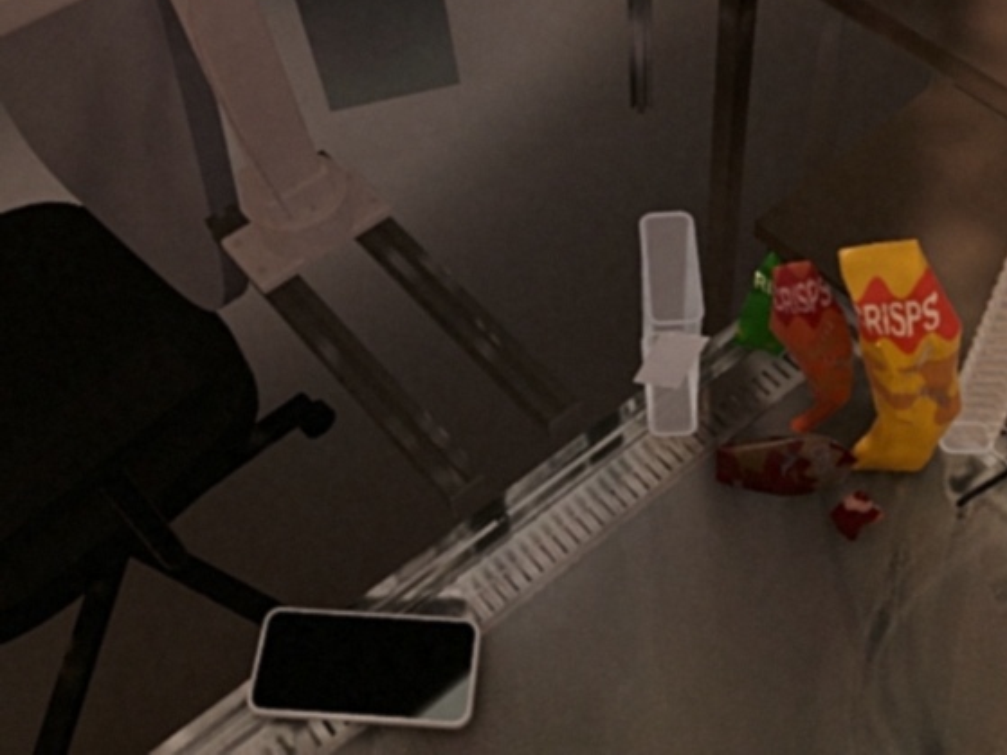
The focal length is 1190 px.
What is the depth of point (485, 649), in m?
0.830
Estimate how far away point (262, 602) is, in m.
1.549
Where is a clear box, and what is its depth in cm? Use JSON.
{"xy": [663, 343], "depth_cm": 80.9}
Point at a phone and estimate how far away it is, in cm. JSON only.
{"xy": [382, 660], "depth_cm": 81.3}
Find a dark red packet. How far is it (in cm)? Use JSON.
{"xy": [762, 471], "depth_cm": 85.4}
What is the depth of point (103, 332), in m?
1.345
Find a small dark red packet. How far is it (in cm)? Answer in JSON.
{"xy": [856, 512], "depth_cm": 83.2}
